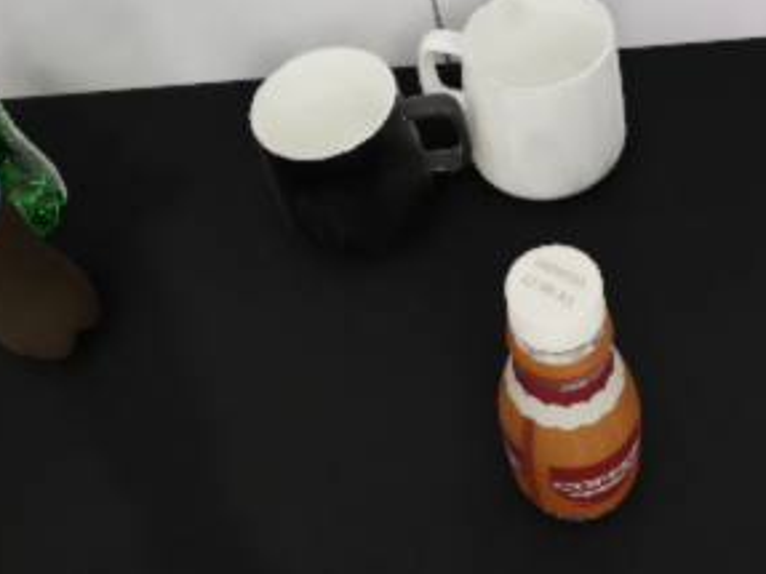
(1) gripper aperture needed for the cup near 353,110? Round it.
Solution: 12 cm.
(2) What's the camera depth reading for the cola? Round it.
Solution: 49 cm.
(3) I want the one farther from the camera, the white cup near 569,132 or the orange brown coffee bottle near 567,353.
Solution: The white cup.
